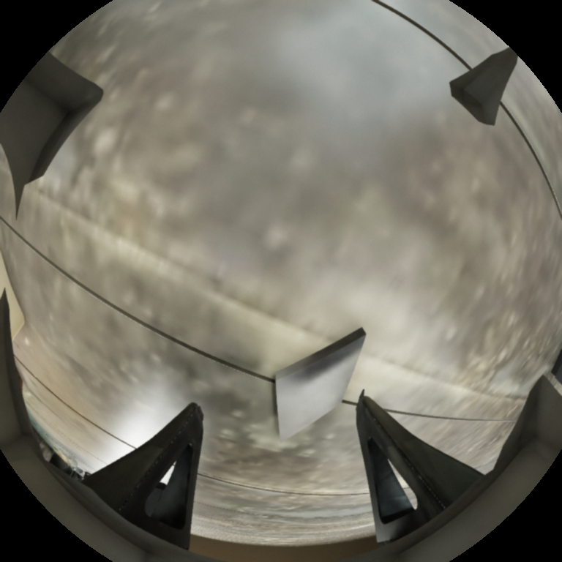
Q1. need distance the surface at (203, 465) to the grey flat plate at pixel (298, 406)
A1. 139 mm.

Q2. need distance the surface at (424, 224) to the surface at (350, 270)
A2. 36 mm.

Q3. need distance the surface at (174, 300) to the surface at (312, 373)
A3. 67 mm.

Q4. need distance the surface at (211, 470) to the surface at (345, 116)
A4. 267 mm.

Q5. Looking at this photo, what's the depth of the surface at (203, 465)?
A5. 148 mm.

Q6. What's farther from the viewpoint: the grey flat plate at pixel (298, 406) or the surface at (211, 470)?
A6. The surface at (211, 470).

